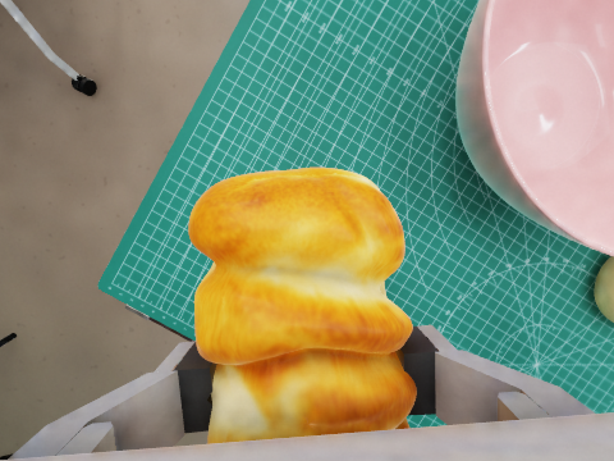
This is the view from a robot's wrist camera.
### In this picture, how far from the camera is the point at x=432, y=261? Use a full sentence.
In this image, the depth of the point at x=432, y=261 is roughly 22.3 centimeters.

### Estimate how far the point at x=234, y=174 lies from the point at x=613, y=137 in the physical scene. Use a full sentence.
Measured point to point, the point at x=613, y=137 and the point at x=234, y=174 are 29.3 centimeters apart.

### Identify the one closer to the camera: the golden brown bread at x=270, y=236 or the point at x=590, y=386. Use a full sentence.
Between the golden brown bread at x=270, y=236 and the point at x=590, y=386, the one closer to the camera is the golden brown bread at x=270, y=236.

